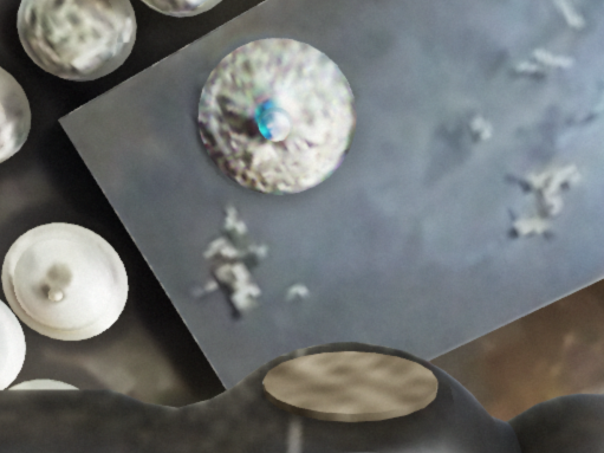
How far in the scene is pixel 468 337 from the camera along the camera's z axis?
16.1 cm

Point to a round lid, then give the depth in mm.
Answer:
[58, 263], 172 mm

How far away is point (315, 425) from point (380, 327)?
0.101 m

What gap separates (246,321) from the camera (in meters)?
0.161

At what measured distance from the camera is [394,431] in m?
0.060

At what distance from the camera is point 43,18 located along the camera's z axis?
5.75 inches

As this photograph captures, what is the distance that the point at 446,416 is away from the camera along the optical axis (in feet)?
0.203

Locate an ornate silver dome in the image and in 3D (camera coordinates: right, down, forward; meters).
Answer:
[283,89], at (-0.003, -0.024, 0.142)

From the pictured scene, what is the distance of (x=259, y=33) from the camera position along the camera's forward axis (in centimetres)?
14.4

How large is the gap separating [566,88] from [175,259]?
79 mm

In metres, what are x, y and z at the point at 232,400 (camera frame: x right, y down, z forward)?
(-0.006, 0.014, 0.067)

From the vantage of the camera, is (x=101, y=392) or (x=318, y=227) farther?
(x=318, y=227)

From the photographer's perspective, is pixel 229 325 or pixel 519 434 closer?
pixel 519 434

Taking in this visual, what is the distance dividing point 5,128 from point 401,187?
0.076 meters

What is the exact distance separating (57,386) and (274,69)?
0.297 ft

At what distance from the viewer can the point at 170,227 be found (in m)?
0.156

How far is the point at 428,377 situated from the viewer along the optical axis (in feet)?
0.215

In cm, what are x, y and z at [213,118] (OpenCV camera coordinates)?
(-1.6, -1.9, 14.6)
